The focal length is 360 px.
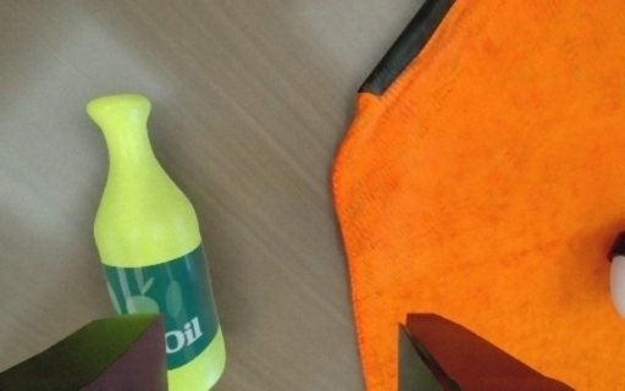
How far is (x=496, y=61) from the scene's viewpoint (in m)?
0.15

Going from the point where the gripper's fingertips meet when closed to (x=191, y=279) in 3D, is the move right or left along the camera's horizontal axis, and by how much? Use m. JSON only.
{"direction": "left", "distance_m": 0.034}

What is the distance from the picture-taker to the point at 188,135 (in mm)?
137

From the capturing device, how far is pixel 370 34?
0.14 meters

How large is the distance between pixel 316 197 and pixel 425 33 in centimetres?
7.5

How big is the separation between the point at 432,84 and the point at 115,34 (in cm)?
12.0

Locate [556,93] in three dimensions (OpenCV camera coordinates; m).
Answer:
(0.106, -0.044, 0.156)

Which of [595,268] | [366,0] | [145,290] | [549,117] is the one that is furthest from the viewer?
[595,268]

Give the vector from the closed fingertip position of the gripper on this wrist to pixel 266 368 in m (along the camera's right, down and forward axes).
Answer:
(-0.014, 0.045, 0.082)

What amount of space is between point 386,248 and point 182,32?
0.385 feet

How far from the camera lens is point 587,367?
0.20 meters

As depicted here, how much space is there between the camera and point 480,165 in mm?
157

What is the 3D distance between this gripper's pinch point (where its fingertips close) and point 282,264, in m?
0.07

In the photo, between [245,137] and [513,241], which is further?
[513,241]

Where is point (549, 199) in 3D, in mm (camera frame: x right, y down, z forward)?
(111, 2, 167)

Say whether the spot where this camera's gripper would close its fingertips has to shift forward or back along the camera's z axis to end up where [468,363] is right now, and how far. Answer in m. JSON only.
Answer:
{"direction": "back", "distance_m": 0.027}

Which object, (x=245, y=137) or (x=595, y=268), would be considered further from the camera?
(x=595, y=268)

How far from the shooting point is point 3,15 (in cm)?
11.9

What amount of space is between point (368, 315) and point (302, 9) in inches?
5.16

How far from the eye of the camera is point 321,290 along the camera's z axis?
0.16 metres

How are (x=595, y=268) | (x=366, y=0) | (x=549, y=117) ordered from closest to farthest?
(x=366, y=0) → (x=549, y=117) → (x=595, y=268)

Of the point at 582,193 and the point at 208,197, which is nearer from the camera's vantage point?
the point at 208,197

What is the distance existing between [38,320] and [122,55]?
0.11m

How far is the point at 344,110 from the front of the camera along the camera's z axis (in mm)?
145

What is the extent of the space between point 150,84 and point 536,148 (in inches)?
6.40

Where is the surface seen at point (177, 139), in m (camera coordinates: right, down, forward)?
(-0.051, -0.021, 0.137)

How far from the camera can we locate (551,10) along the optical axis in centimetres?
14.7
